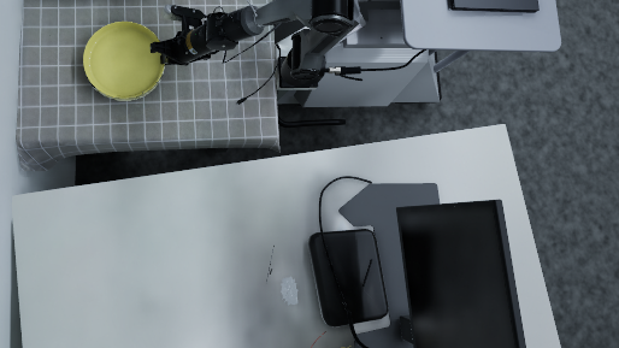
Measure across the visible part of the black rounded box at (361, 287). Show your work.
Actual size ≈ 20.1 cm
Edge pixels: (348, 230), (370, 320)
Apparent size = √((370 − 348)² + (320 − 230)²) = 93 px
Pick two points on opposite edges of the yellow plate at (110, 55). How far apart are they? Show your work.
Actual size ≈ 18.0 cm
Edge pixels: (115, 23), (130, 97)
Apparent size = √((130 − 115)² + (97 − 23)²) = 76 px
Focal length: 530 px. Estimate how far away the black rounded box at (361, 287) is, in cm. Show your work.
Depth = focal length × actual size ÷ apparent size = 530 × 20.1 ÷ 93 = 114.5 cm
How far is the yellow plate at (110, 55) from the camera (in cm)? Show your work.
Depth = focal length × actual size ÷ apparent size = 530 × 18.0 ÷ 76 = 125.5 cm
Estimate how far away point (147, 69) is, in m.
1.24
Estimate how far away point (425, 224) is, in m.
0.99
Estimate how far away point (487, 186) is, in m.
1.31
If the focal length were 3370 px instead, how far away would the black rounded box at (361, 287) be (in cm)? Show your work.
Depth = focal length × actual size ÷ apparent size = 3370 × 20.1 ÷ 93 = 728.4 cm
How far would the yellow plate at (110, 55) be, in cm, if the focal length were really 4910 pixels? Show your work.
Depth = focal length × actual size ÷ apparent size = 4910 × 18.0 ÷ 76 = 1162.9 cm
